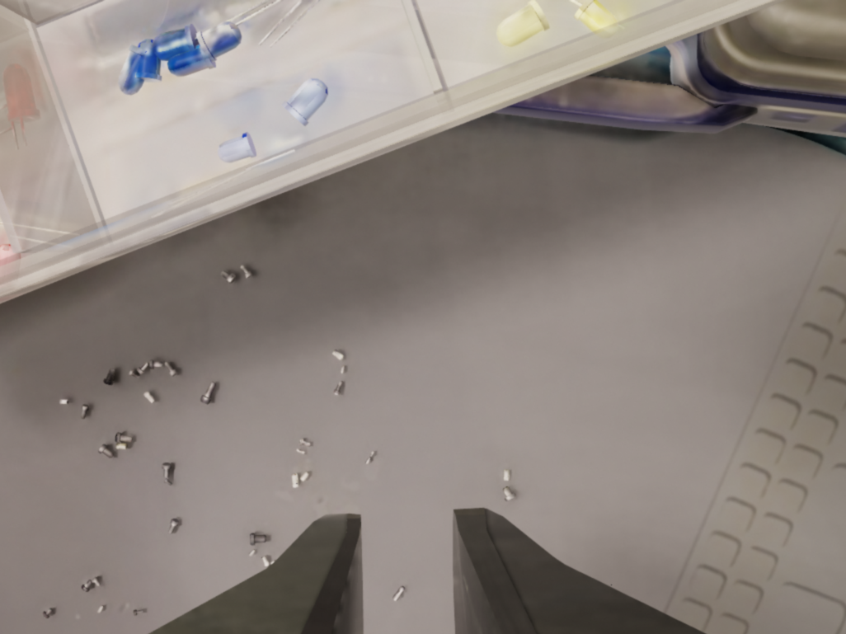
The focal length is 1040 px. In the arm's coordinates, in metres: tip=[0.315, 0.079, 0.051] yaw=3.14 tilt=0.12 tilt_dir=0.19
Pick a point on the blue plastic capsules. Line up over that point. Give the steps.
Blue plastic capsules: pixel (185, 54)
Spot straight below the gripper: (464, 432)
Gap right in the image ≈ -0.045 m
Gap up in the image ≈ 0.081 m
Image right, in the arm's axes = (cos(yaw), sin(yaw)) = (cos(3.14), sin(3.14)) = (-1.000, 0.002)
Image up, in the arm's axes = (-sin(yaw), cos(yaw)) = (-0.002, -1.000)
Move = gap right × image right + gap up × image up = -0.045 × (-1.000, 0.002) + 0.081 × (-0.002, -1.000) = (0.045, -0.081) m
New position = tip + move = (0.315, 0.079) + (0.045, -0.081) = (0.360, -0.002) m
Distance to move = √(0.045² + (-0.081)²) = 0.093 m
Lined up to begin with (within 0.02 m)? 0.093 ≥ 0.02, so no
